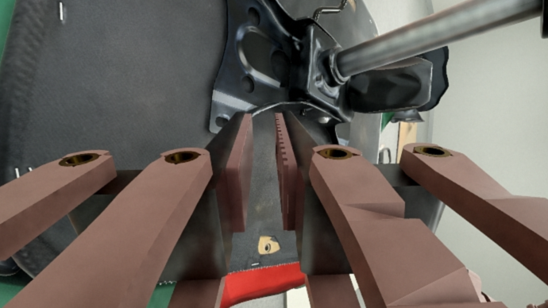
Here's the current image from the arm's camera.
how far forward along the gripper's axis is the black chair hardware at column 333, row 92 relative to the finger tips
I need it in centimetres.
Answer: Approximately 17.9 cm
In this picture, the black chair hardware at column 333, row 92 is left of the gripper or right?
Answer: Right
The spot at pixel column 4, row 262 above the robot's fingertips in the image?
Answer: No
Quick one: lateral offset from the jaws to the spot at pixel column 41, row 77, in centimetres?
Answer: 12.5 cm left
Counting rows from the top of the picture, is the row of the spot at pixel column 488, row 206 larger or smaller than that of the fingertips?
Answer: Larger
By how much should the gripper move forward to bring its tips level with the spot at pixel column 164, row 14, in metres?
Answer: Approximately 0.116 m
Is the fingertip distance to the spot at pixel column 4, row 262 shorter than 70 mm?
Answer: No
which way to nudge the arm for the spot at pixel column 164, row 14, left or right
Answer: Left
